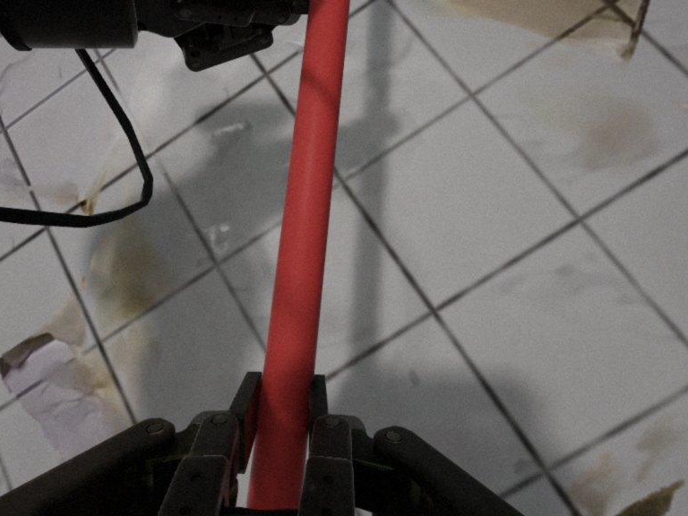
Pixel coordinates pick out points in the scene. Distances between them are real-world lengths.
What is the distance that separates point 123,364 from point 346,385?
0.226 metres

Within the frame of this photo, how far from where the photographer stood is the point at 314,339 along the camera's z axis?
5.74 inches

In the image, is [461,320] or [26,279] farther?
[26,279]

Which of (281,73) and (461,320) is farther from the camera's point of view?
(281,73)

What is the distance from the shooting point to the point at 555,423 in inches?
11.67

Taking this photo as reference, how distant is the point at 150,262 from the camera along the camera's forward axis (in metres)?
0.334

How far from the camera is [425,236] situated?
0.324 m

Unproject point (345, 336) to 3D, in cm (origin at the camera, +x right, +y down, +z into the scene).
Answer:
(-0.1, 7.2, 31.4)

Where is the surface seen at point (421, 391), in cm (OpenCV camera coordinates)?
(6.5, 11.6, 30.4)

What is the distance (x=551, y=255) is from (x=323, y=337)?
0.693 ft

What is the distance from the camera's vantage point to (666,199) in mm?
319

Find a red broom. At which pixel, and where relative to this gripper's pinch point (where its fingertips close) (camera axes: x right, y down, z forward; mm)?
(293, 286), offset (4, -50, -7)

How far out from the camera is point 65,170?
356 millimetres

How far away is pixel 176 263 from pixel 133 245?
0.181 feet

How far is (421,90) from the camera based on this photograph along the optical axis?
0.346m

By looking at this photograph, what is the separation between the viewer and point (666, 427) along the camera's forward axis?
293 millimetres

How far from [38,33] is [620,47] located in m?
0.444

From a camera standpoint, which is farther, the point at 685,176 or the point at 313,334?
the point at 685,176
